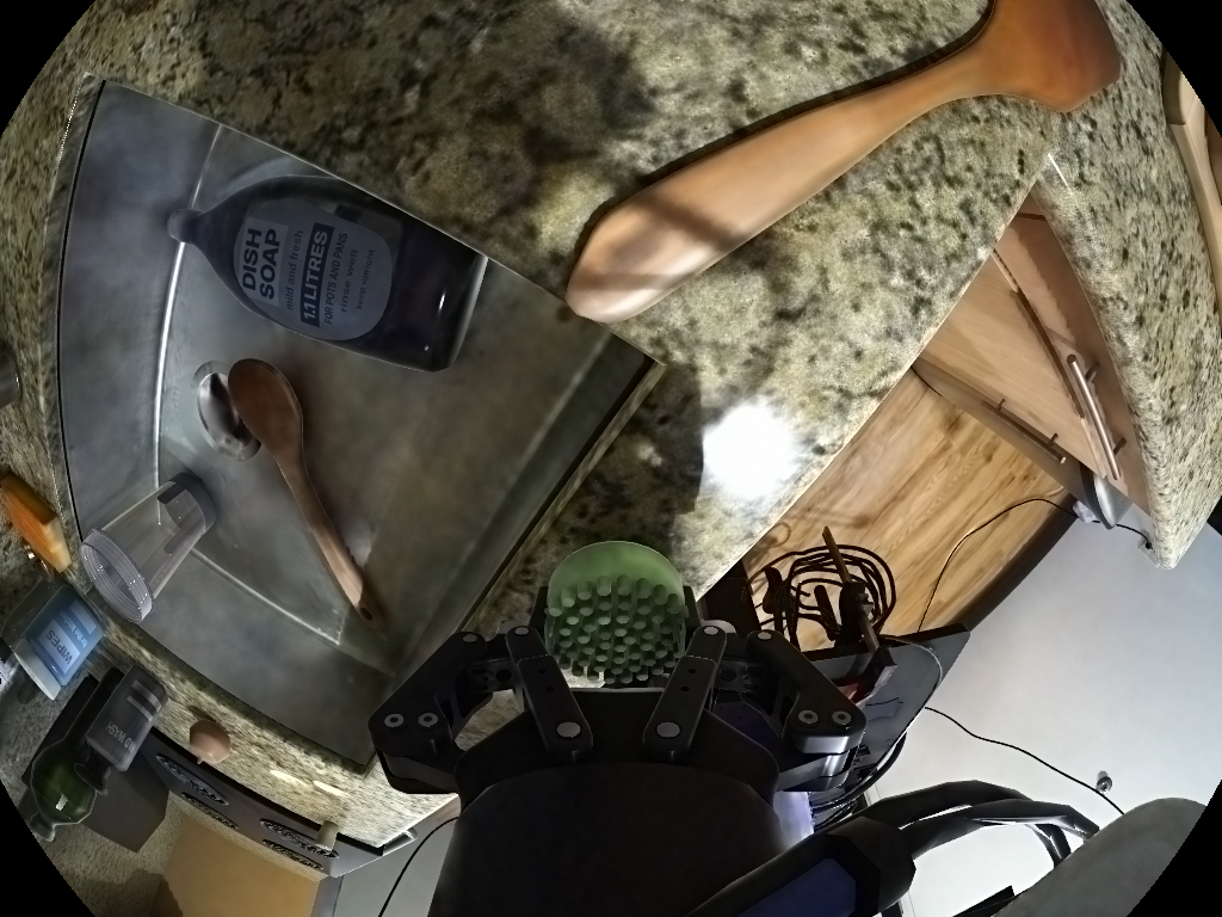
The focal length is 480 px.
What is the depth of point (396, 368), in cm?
33.6
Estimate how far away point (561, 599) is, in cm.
16.9
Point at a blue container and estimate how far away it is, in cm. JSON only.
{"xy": [100, 633], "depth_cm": 29.5}
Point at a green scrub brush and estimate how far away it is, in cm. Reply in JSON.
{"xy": [594, 611], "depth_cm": 17.8}
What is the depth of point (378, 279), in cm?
24.6
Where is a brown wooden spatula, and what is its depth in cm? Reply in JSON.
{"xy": [755, 166], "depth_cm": 13.3}
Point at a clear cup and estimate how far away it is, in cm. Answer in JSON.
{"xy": [136, 549], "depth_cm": 27.6}
